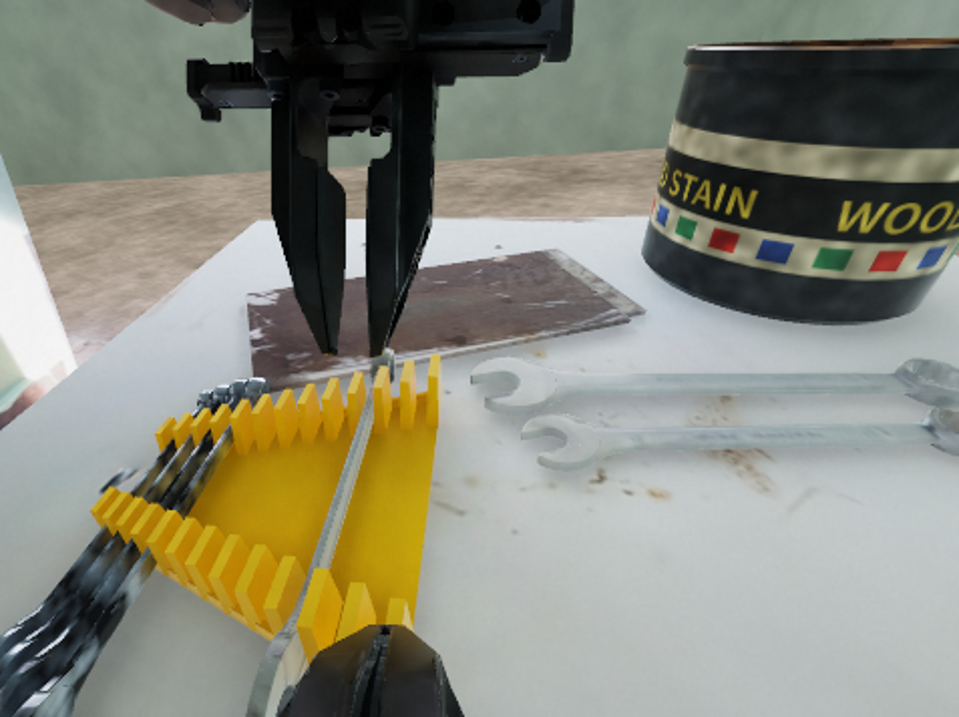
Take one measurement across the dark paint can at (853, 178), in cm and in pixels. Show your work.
True size ≈ 12.9 cm
Endpoints: (853, 40), (853, 324)
Apparent size = 324 − 40 = 284 px
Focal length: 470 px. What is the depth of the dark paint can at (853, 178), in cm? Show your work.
Depth = focal length × true size / apparent size = 470 × 12.9 / 284 = 21.3 cm
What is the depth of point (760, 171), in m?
0.221
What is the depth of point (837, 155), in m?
0.202
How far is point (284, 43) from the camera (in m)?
0.107
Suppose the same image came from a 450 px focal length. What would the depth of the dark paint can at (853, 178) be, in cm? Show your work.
Depth = focal length × true size / apparent size = 450 × 12.9 / 284 = 20.4 cm
